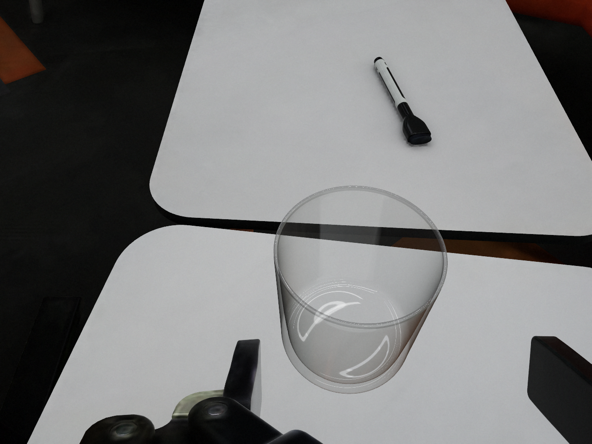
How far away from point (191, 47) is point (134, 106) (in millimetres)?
1038

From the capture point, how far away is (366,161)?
0.389 m

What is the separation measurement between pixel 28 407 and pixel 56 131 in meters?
0.844

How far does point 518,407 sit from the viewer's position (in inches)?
10.46

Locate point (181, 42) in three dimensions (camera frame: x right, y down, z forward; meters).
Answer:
(-0.405, -0.632, 1.679)

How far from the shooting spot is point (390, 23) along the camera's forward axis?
53.1 centimetres

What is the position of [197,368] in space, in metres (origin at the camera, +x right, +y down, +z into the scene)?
(-0.058, 0.086, 0.279)

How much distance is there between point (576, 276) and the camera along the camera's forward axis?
320 millimetres

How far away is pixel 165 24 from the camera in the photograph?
175.7 centimetres

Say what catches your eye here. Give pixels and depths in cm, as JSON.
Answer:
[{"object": "clear cup", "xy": [355, 310], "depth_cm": 29.9}]

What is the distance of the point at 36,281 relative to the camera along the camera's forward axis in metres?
1.051

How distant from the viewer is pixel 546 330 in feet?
0.969

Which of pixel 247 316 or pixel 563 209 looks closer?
pixel 247 316

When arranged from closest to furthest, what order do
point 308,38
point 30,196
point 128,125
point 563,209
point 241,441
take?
point 241,441 < point 563,209 < point 308,38 < point 30,196 < point 128,125

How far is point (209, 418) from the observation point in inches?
4.03

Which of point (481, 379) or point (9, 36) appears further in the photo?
point (9, 36)

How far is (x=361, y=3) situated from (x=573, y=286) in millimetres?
400

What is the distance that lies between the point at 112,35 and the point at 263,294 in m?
1.691
